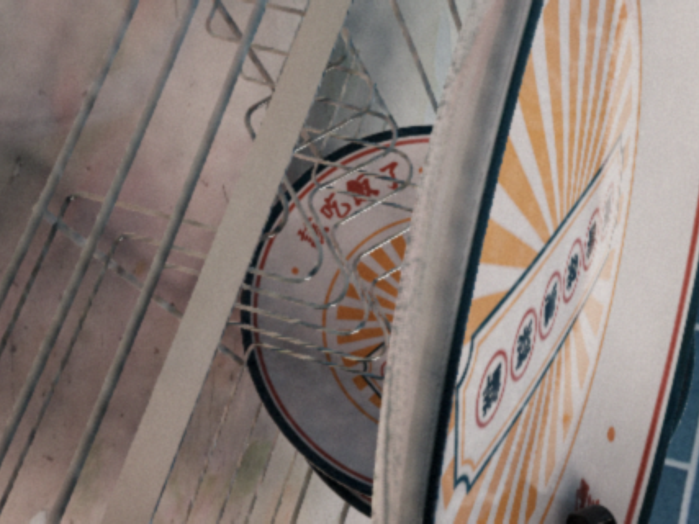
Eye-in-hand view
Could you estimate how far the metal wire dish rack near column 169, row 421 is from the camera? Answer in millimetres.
Looks like 234 millimetres.

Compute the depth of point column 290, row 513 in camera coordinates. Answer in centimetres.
Approximately 58.7 centimetres.

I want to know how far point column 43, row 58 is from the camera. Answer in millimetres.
It's about 327 millimetres away.

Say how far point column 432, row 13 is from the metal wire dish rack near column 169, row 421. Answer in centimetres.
Approximately 47.9 centimetres.

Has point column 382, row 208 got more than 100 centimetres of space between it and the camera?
Nope

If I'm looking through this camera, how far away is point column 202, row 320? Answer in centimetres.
Its depth is about 24.3 centimetres.

